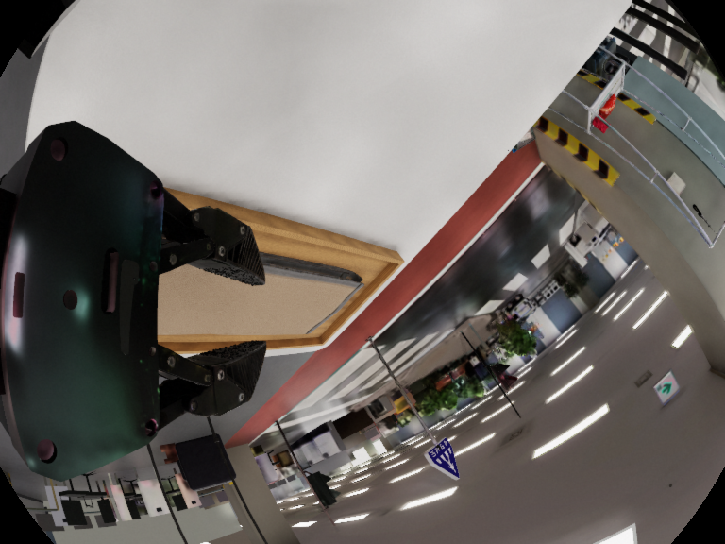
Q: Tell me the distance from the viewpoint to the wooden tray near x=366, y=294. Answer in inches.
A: 20.7 inches.
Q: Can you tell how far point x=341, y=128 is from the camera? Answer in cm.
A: 26.2 centimeters.
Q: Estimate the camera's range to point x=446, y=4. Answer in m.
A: 0.184 meters.
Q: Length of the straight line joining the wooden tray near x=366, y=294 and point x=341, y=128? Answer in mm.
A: 324 millimeters.
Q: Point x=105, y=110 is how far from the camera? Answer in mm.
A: 126 millimeters.
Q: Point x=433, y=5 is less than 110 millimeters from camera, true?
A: No.
